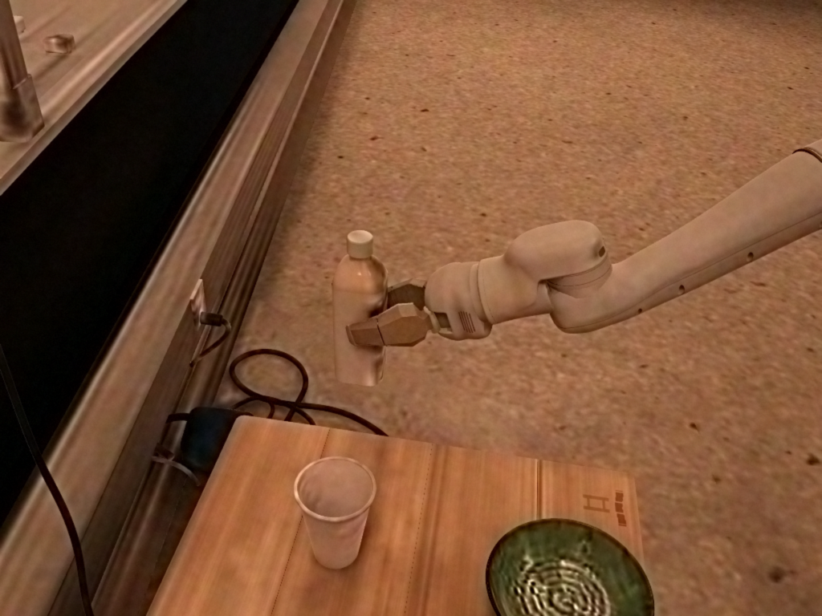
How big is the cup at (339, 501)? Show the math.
Actual span ~ 13.6 cm
Opposite edges: (324, 457), (357, 554)
Span in the image = sqrt((357 - 324)**2 + (554 - 457)**2) = 102 px
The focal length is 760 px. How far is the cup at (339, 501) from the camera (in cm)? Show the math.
Distance from the camera = focal length * actual span / span in the image = 760 * 13.6 / 102 = 101.3 cm
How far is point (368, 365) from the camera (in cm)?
94.8
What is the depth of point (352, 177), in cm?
276.6
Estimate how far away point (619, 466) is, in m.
1.73
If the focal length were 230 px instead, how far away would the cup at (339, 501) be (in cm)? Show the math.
Distance from the camera = focal length * actual span / span in the image = 230 * 13.6 / 102 = 30.7 cm
